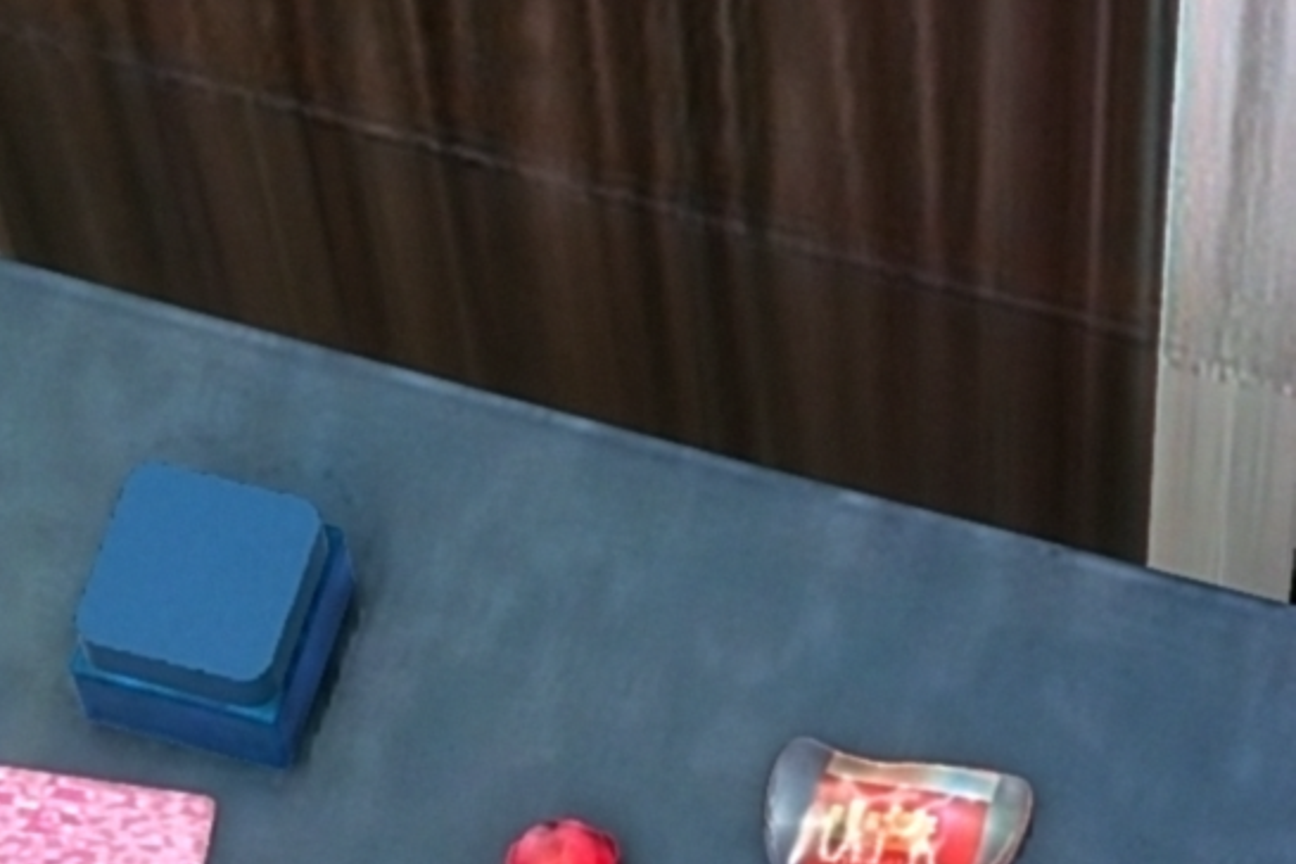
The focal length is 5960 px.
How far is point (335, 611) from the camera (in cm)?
168.3
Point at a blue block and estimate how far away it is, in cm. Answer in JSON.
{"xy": [214, 642], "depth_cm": 163.9}
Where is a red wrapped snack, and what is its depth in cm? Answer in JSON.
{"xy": [853, 801], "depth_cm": 164.0}
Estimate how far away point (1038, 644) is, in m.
1.66
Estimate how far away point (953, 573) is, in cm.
167.5
